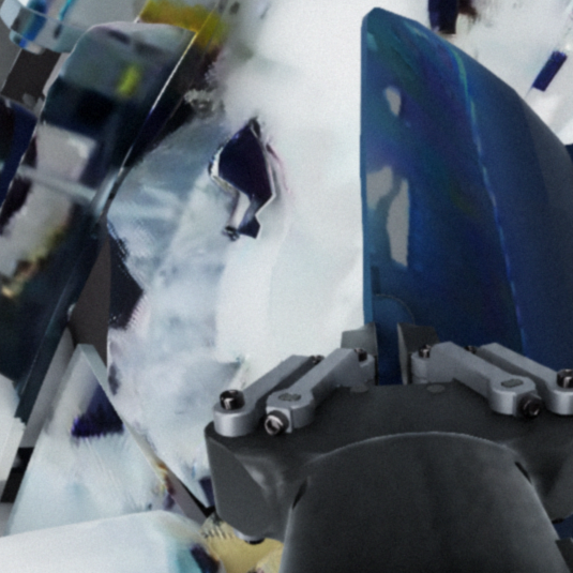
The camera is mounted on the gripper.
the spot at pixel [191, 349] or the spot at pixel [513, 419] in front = spot at pixel [513, 419]
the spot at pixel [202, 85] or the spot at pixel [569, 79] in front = spot at pixel [569, 79]
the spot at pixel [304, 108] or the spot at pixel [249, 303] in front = spot at pixel [304, 108]
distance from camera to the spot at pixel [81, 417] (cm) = 103
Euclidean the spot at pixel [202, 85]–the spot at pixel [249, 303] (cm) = 36
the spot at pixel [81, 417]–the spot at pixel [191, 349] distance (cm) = 41
